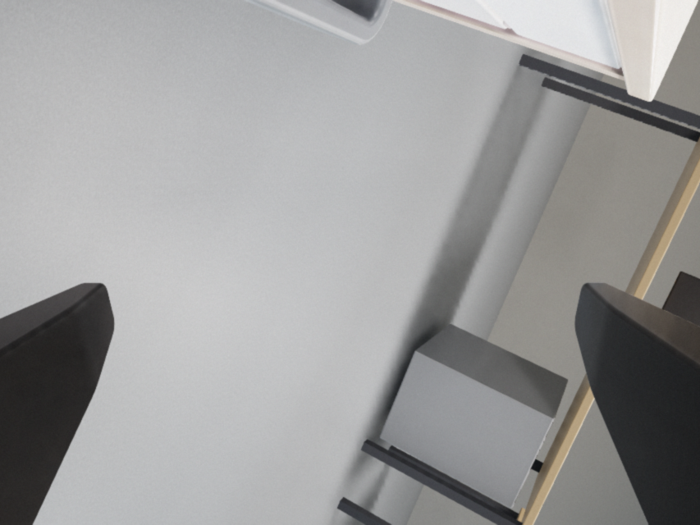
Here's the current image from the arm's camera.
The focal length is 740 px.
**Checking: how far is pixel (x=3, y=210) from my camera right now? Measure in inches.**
About 31.0 in.

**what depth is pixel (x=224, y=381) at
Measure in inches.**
Looks like 59.6 in.

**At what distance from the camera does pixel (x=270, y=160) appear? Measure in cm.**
It's 128.4 cm away.

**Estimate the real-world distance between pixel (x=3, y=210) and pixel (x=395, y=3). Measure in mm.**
I get 954 mm.

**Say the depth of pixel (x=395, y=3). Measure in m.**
1.484 m, roughly.

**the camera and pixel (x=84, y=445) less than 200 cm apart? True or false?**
true

